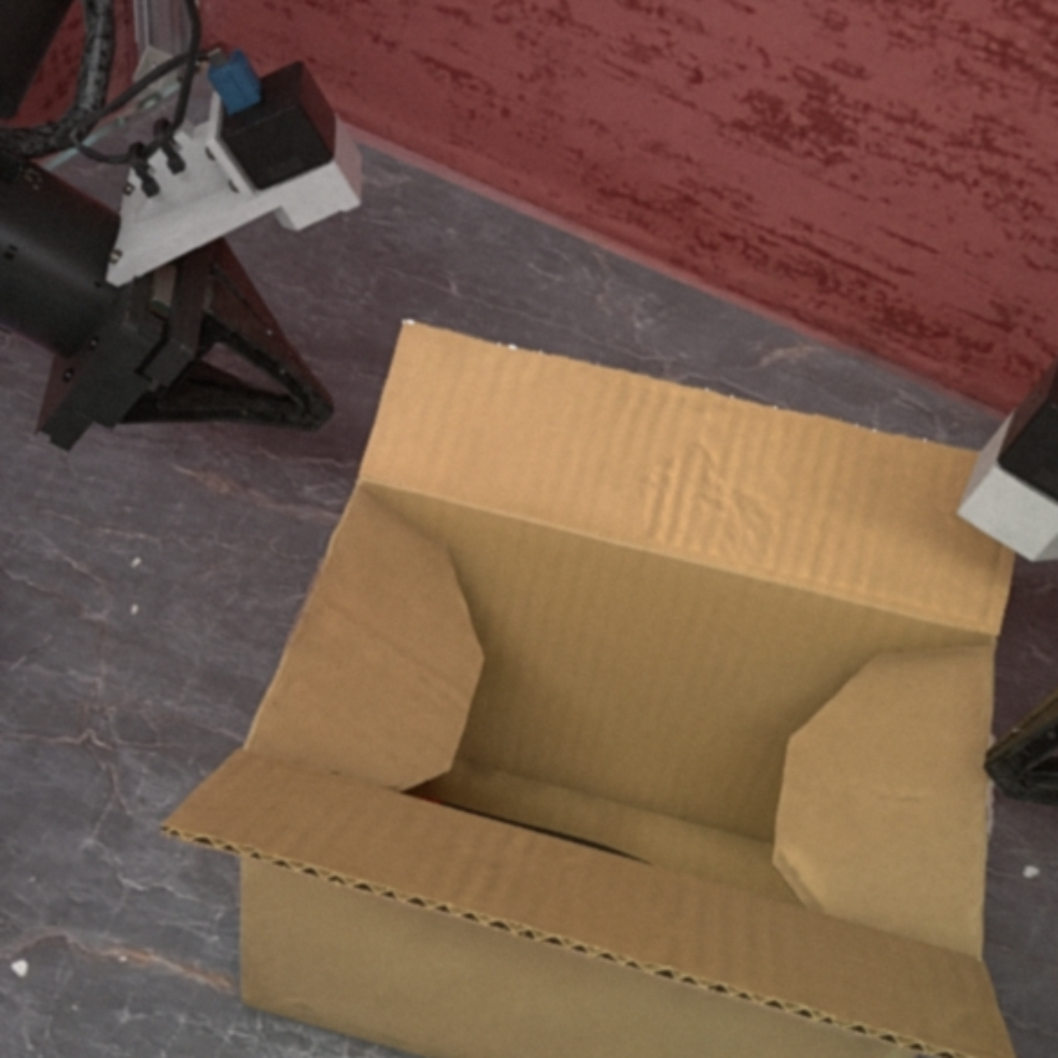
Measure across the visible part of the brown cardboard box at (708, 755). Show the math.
Real size ~ 23.5 cm
Edge pixels: (287, 633), (990, 837)
Size in pixels = sqrt((990 - 287)**2 + (837 - 633)**2) = 732 px
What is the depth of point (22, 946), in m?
0.605
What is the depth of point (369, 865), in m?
0.422
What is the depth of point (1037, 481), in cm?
41.2
